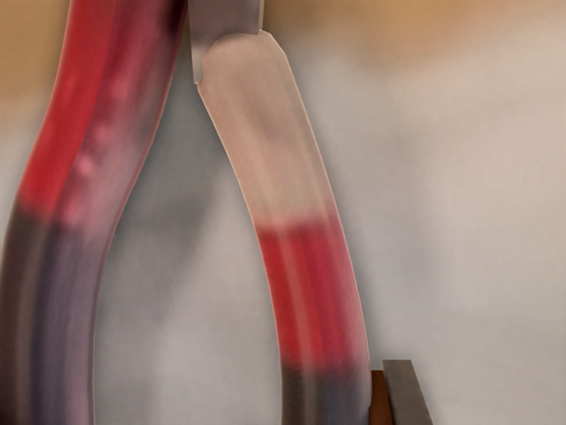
Q: Tell me the distance between the camera and the surface at [203, 350].
A: 4.5 in.
Q: Less than 5.5 in from the camera: is that where the surface at [45, 87] is?
A: Yes.
Q: How far is the surface at [74, 330] from me, looking through this camera?
A: 3.6 in.
Q: From this vantage point, how far off is the surface at [196, 322]?
A: 4.5 in.
Q: How much distance separates the camera from the surface at [417, 392]?
A: 3.7 in.
Q: camera to the surface at [382, 342] distance pls
A: 4.5 in.
Q: Tell me the distance between the surface at [203, 350] and the surface at [111, 278].
A: 0.8 in.
Q: What's the depth to the surface at [111, 278]?
A: 4.4 in.
